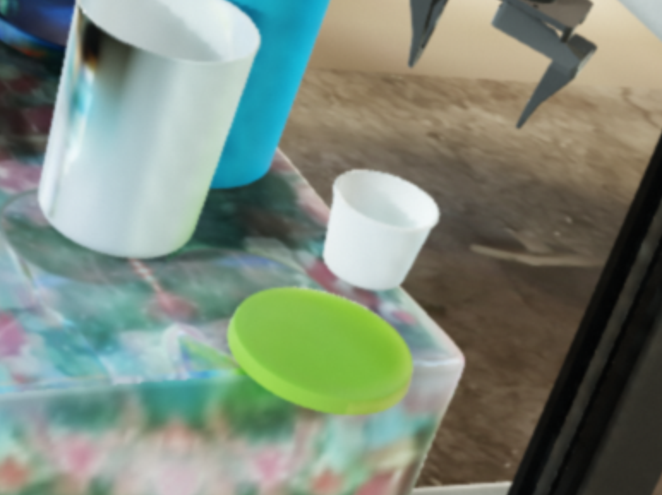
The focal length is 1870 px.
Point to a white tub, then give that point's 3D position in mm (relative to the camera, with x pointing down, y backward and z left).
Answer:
[122,132], at (-81, -1326, 147)

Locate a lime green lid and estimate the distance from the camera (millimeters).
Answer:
(335, 341), 1354 millimeters

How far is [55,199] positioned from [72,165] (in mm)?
37

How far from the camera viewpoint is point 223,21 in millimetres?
1404

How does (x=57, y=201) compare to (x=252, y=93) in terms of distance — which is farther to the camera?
(x=252, y=93)

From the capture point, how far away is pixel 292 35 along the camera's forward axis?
1.459 m

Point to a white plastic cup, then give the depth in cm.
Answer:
(373, 201), 149.0 cm

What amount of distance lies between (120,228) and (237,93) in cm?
13.1

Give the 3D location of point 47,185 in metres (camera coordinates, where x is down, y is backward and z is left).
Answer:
(-0.046, -1.389, 0.209)

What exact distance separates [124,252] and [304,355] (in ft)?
0.527

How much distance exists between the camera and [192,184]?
1371mm

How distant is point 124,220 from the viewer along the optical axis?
136.4cm

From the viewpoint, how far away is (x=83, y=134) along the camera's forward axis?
1.341 m

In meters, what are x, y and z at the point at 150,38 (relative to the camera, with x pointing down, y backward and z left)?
(-0.159, -1.426, 0.137)

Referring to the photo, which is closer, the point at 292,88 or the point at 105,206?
the point at 105,206

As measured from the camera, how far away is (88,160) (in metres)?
1.346

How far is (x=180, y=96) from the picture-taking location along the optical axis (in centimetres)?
131.2

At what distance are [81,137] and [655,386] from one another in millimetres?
788

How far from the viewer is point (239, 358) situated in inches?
51.89

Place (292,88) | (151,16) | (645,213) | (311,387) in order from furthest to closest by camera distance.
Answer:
(645,213) → (292,88) → (151,16) → (311,387)
